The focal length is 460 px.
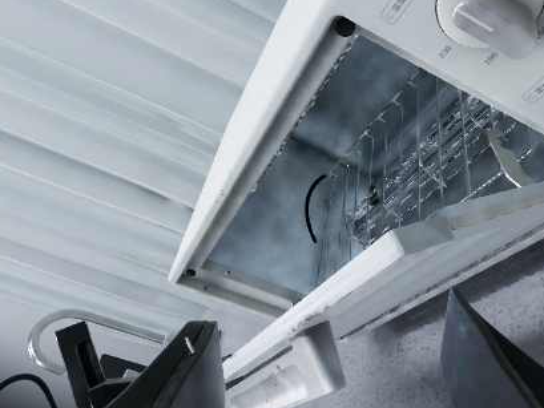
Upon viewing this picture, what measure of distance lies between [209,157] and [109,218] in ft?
1.384

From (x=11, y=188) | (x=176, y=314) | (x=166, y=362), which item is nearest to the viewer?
(x=166, y=362)

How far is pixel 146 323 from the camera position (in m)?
1.764

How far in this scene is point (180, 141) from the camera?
89.4cm

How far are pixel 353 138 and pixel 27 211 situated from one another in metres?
0.989

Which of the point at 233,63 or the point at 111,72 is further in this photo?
the point at 111,72

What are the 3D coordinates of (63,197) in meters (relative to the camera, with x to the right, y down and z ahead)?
(-0.519, -0.018, 1.185)

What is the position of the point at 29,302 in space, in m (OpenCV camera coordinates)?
(-0.904, 0.368, 1.801)

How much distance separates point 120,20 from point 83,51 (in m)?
0.112

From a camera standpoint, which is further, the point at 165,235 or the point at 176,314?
the point at 176,314

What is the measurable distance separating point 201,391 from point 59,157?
1.057m

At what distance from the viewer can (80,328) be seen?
30.2 centimetres

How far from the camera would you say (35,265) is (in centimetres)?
150.2

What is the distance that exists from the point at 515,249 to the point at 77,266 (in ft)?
4.789

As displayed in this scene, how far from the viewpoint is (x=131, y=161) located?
98.7cm

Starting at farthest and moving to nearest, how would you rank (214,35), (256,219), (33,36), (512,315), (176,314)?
(176,314)
(33,36)
(214,35)
(256,219)
(512,315)

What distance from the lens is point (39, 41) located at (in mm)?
763

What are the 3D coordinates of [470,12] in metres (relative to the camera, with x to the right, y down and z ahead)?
(0.063, -0.061, 0.139)

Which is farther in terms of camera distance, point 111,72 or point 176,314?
point 176,314

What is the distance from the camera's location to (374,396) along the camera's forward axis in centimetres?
40.4

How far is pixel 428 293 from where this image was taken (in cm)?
32.5

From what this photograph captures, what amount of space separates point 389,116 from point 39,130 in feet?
2.525

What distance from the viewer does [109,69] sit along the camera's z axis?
0.780 meters
